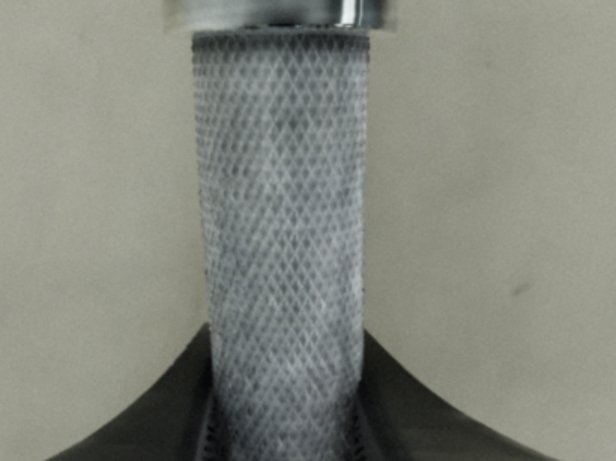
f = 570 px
Input: What depth would a depth sensor at the camera report for point (36, 105)? Report lengths in inches. No need to be exact.
Output: 6 inches
Input: Depth estimate for the silver dumbbell bar at (286, 113), please. Report lengths in inches. No need to be exact.
Output: 3 inches
Input: I'm trying to figure out how much farther back point (3, 53) is than point (224, 272). Any idea? Report lengths in inches. No need to be exact.
Output: 3 inches
Input: Measure the silver dumbbell bar at (286, 113) to point (36, 105), straight line. Report lengths in inches. No need to be exact.
Output: 4 inches
Input: Report the depth value at point (283, 116). Report lengths in inches. No need to be exact.
Output: 3 inches
Input: Where along the depth axis is point (601, 395), counting from the camera? Report lengths in inches. No need to be exact.
Output: 7 inches
Input: depth of point (9, 122)
Report lengths in inches. No need to be exact.
Output: 6 inches
